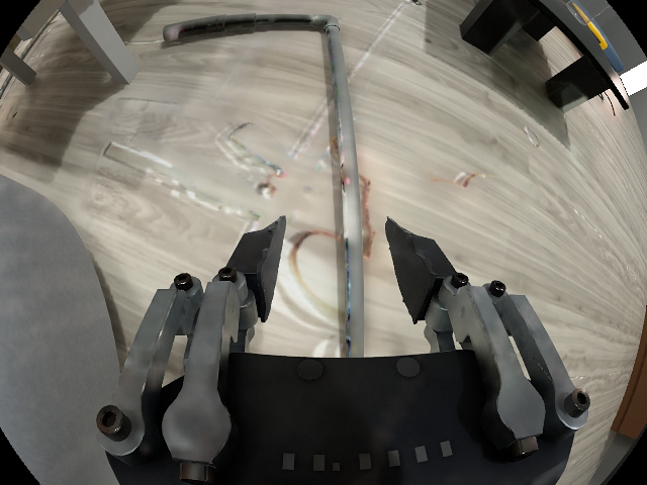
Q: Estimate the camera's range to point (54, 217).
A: It's roughly 18.3 cm from the lens.
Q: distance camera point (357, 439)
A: Roughly 3.2 cm from the viewpoint.
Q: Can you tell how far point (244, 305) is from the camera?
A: It's about 6.9 cm away.
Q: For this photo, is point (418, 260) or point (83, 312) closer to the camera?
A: Point (418, 260), by the look of it.
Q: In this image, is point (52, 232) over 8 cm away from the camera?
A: Yep
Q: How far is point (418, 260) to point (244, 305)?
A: approx 5.9 cm
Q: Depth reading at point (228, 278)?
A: Approximately 6.6 cm.
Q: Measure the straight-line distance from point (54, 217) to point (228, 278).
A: That's roughly 32.0 cm.
